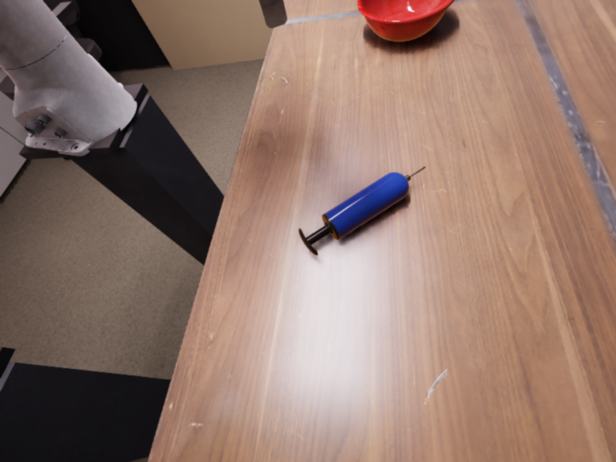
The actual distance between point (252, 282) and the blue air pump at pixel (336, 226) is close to 12 centimetres.
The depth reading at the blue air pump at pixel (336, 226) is 36 centimetres.
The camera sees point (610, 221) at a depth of 33 centimetres.
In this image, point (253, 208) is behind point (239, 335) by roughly 8 centimetres.
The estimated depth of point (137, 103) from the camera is 60 centimetres.
